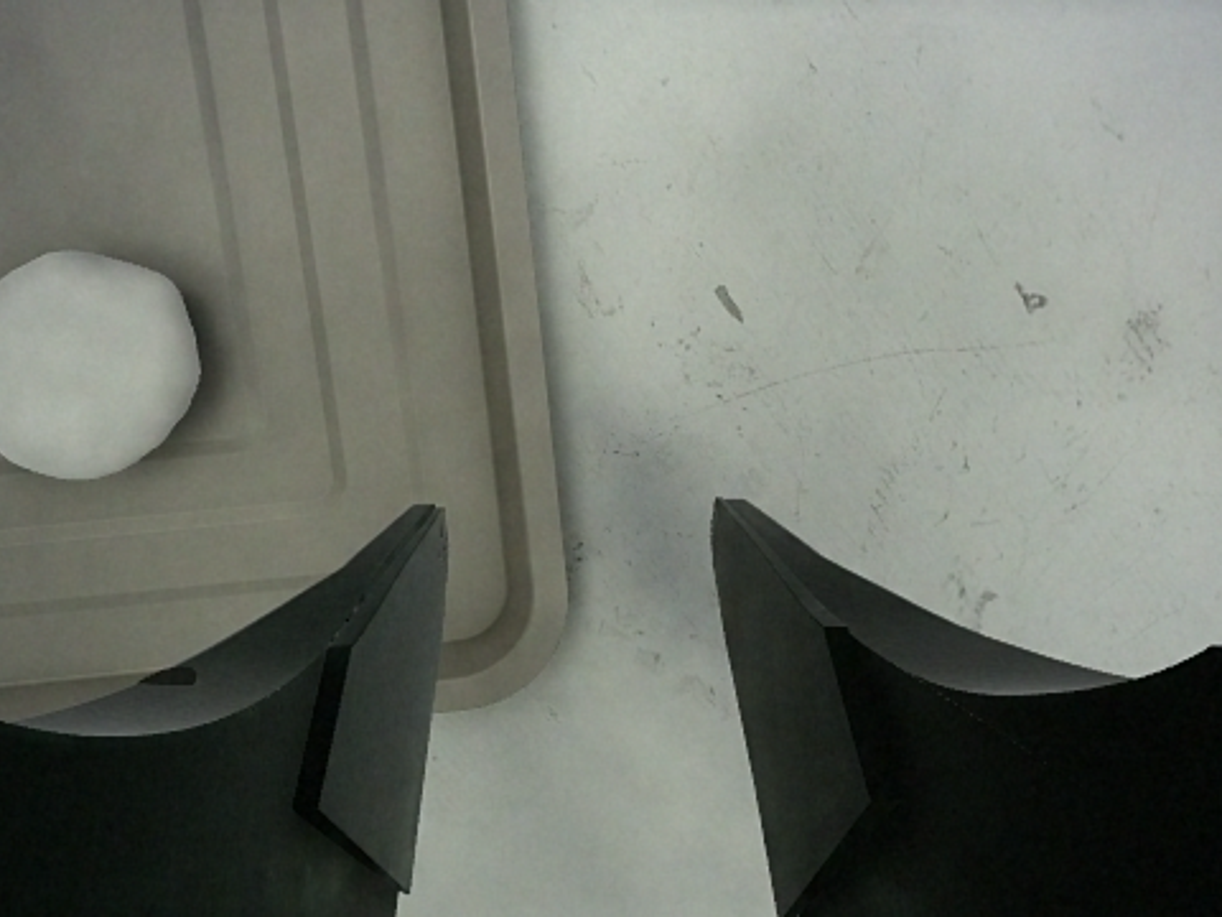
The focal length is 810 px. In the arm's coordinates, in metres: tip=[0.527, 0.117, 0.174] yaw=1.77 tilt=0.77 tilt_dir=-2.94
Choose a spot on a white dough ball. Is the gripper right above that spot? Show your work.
White dough ball: pixel (100, 398)
Going straight down, the gripper lands at: (573, 429)
Offset right in the picture: about -0.119 m
Offset up in the picture: about 0.015 m
Picture right, in the arm's axes = (cos(yaw), sin(yaw)) = (cos(1.77), sin(1.77)) = (-0.198, 0.980)
Picture up, in the arm's axes = (-sin(yaw), cos(yaw)) = (-0.980, -0.198)
Move = offset right * picture right + offset up * picture up = -0.119 * (-0.198, 0.980) + 0.015 * (-0.980, -0.198) = (0.009, -0.120) m
New position = tip + move = (0.527, 0.117) + (0.009, -0.120) = (0.536, -0.003) m
Length of the move = sqrt(0.009^2 + (-0.120)^2) = 0.120 m
Lined up (within 0.02 m)? 0.120 >= 0.02, so no
